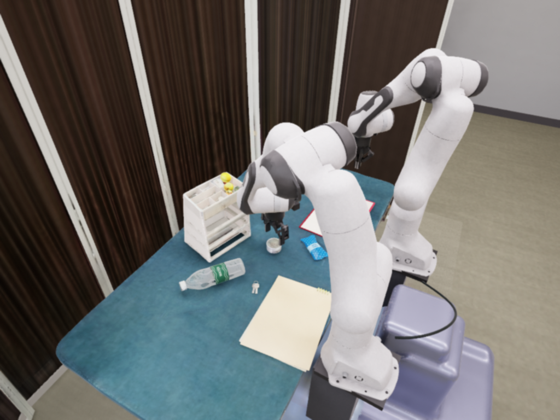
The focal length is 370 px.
Input: The clear water bottle at (237,269) nearer to the lens than the spot at (364,217)?
a) No
b) Yes
Output: a
Input: I need the actual distance from the cream stationery at (291,303) to the clear water bottle at (237,269), not the on-screen one.
a) 1.4 ft
b) 0.7 ft
c) 0.4 ft
Output: b
Input: Roughly how far is the blue snack packet at (314,248) from the spot at (194,257) in the actual scene?
a) 1.1 ft
b) 1.5 ft
c) 2.1 ft
Output: b
Input: Give an estimate of the distance between the spot at (397,314) and the spot at (147,64).
a) 4.9 ft
b) 7.9 ft
c) 20.4 ft
d) 12.7 ft
Output: a
Input: How far away does the cream stationery at (291,303) sit from the point where this was shot?
a) 6.5 ft
b) 4.1 ft
c) 10.4 ft
Output: b
